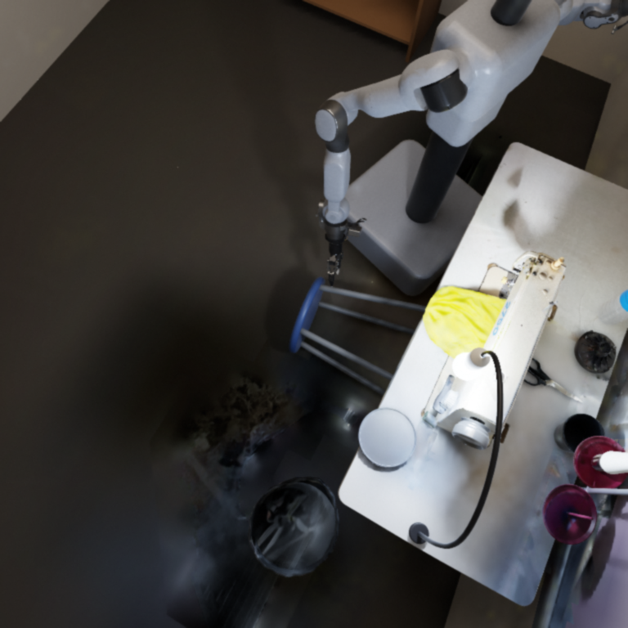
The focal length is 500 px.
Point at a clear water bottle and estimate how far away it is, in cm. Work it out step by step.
Position in the image: (620, 311)
Edge pixels: (610, 299), (623, 320)
Size in pixels = sqrt((623 - 610)^2 + (320 - 299)^2) = 25 px
Physical size: about 6.2 cm
Depth = focal length * physical size / size in pixels = 500 * 6.2 / 25 = 124.0 cm
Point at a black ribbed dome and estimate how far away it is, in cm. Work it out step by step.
Position in the image: (595, 352)
Edge pixels: (581, 366), (609, 338)
Size in pixels = sqrt((609 - 581)^2 + (366 - 338)^2) = 40 px
Physical size: about 10.6 cm
Depth = focal length * physical size / size in pixels = 500 * 10.6 / 40 = 132.5 cm
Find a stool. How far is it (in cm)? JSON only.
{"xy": [313, 296], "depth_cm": 188.9}
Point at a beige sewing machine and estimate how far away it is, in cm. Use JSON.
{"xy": [531, 320], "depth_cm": 115.4}
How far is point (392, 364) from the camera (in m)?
2.139
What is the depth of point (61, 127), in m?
2.487
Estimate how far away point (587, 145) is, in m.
2.498
